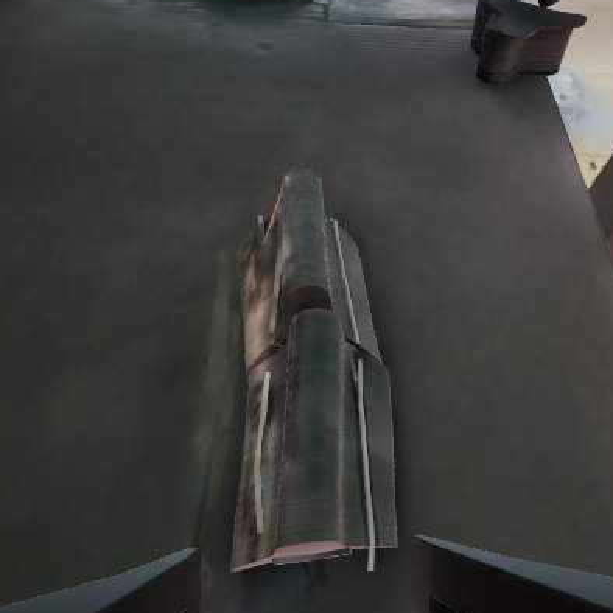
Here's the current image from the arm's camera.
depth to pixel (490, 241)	31 centimeters.
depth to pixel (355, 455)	20 centimeters.
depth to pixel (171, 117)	38 centimeters.
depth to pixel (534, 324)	28 centimeters.
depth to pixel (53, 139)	36 centimeters.
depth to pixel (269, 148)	36 centimeters.
